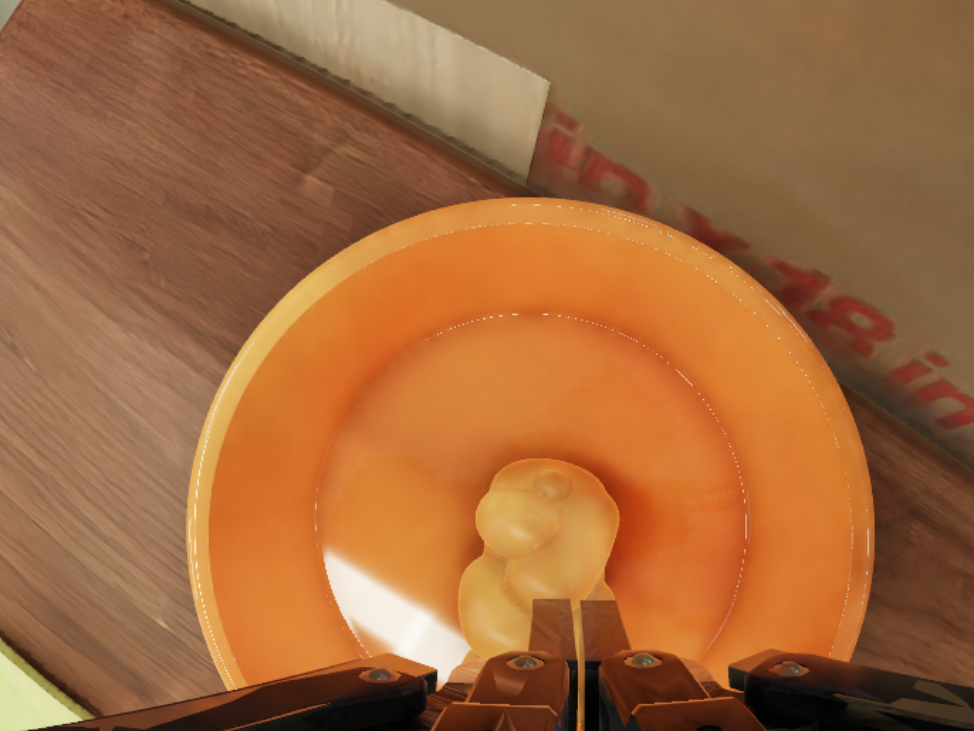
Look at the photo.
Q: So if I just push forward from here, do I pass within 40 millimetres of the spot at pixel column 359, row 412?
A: No
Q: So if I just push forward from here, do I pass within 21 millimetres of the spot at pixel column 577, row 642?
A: Yes
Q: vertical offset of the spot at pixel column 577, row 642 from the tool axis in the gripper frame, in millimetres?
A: For the arm to point straight at the spot at pixel column 577, row 642, its up/down shift in gripper coordinates is 11 millimetres down.
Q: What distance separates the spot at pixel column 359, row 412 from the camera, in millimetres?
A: Roughly 197 millimetres.
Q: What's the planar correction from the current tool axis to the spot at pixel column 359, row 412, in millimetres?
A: The alignment correction needed for the spot at pixel column 359, row 412 in the tool frame is 58 millimetres left and 45 millimetres up.
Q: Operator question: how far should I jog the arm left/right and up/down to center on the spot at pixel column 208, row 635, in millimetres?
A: The move is 86 millimetres left and 8 millimetres down.
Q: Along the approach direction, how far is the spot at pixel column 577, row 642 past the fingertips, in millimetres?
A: Around 34 millimetres to go.
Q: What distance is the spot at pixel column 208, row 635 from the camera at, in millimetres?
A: Around 152 millimetres.
